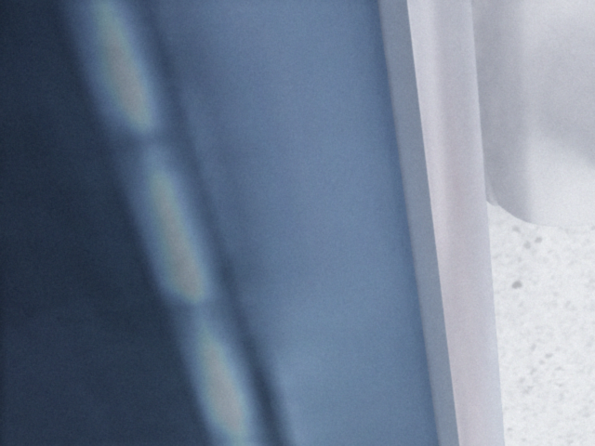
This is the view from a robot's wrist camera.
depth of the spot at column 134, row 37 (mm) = 280
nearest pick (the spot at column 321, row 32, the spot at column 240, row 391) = spot at column 321, row 32
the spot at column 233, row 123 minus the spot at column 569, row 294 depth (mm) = -719
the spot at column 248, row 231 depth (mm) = 320
